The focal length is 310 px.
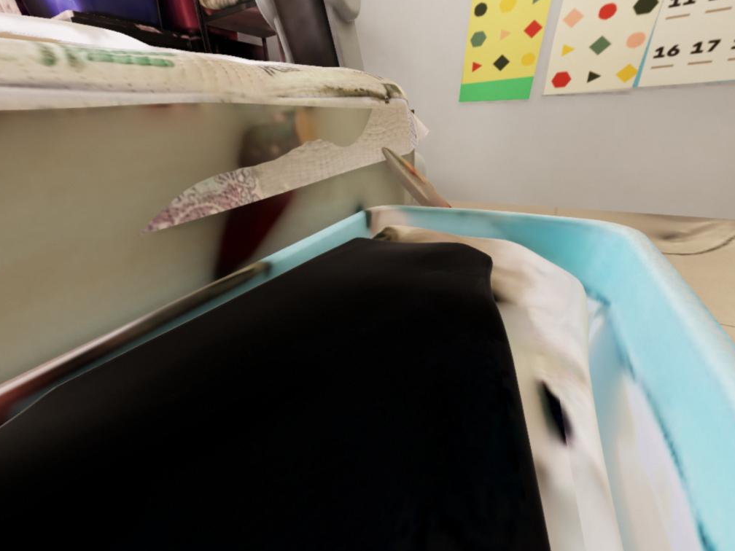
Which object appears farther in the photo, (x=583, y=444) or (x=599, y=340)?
(x=599, y=340)

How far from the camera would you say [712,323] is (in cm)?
17.3

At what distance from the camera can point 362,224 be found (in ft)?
1.39

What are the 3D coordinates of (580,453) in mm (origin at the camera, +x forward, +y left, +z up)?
(127, -88, -74)

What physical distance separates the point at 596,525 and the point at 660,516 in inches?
3.27

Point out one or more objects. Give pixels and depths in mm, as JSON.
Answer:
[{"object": "patterned bedspread", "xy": [45, 67], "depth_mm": 176}]

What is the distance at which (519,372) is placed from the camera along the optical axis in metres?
0.18

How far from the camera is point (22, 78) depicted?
0.547ft

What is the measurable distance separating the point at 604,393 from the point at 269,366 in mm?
266

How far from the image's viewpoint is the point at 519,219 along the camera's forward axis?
1.234ft

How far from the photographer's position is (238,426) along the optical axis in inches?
4.77

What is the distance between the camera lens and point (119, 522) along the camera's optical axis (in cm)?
8.7

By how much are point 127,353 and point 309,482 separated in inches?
5.95

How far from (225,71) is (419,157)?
89.7 centimetres

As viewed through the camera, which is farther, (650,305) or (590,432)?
(650,305)

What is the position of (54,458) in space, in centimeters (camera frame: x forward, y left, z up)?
(10.2, 10.4, -6.1)

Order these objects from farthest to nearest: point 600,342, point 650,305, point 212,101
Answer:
point 600,342 → point 212,101 → point 650,305

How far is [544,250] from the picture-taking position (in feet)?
1.22
